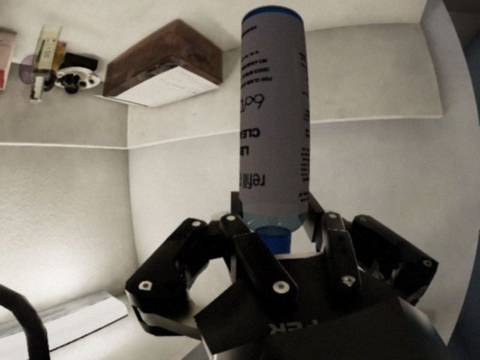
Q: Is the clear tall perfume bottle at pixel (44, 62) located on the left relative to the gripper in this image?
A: yep
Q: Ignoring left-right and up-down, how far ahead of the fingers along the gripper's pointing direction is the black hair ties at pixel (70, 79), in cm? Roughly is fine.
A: 20 cm
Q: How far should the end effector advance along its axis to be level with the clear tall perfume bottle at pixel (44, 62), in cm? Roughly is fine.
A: 10 cm
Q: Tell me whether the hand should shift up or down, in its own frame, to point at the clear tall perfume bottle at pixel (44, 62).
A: up
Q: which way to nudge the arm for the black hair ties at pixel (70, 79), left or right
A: left
